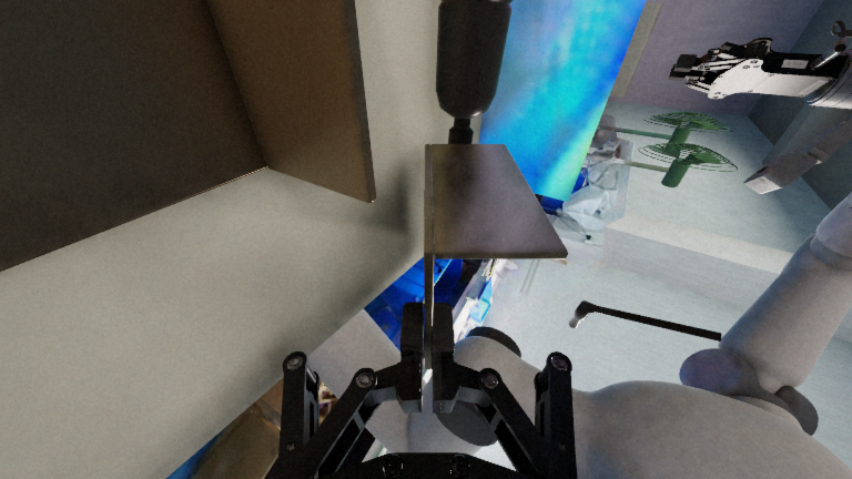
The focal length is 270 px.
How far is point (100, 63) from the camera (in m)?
0.046
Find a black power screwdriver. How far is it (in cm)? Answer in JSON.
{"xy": [463, 88], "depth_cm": 12.6}
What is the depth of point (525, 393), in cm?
39.1
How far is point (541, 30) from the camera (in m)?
0.163
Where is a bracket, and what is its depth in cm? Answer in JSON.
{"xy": [488, 205], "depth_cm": 9.3}
